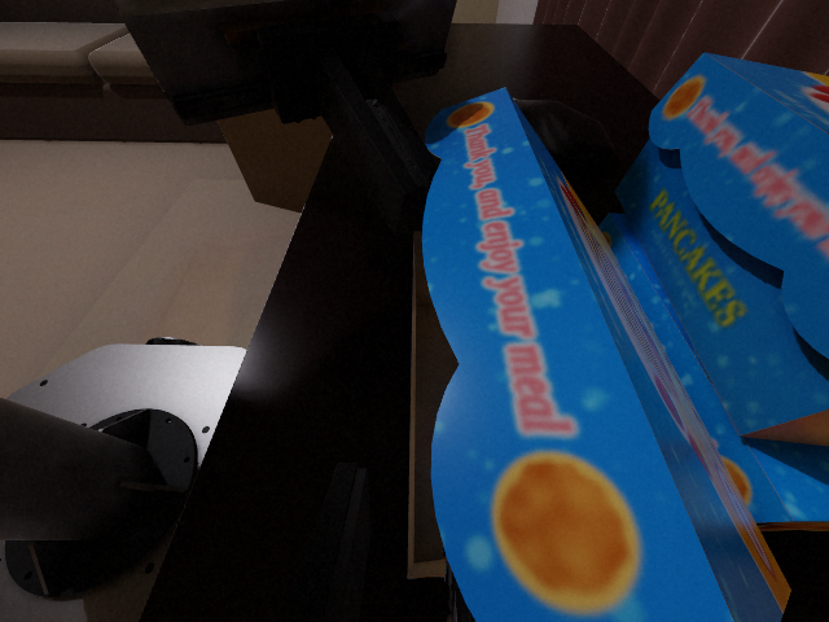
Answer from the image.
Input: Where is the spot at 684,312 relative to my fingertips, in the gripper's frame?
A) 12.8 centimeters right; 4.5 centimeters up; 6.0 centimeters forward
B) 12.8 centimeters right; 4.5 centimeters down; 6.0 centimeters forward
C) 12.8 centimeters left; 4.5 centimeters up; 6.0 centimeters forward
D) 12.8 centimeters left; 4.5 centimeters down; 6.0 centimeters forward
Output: A
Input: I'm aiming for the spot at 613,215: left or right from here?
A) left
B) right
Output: B
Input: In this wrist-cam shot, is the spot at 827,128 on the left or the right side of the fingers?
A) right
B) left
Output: A
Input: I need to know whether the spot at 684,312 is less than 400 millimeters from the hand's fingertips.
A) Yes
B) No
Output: A
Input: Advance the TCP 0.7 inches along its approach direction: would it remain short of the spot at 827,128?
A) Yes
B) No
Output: A
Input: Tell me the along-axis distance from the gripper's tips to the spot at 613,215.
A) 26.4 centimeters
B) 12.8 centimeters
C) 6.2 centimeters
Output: B
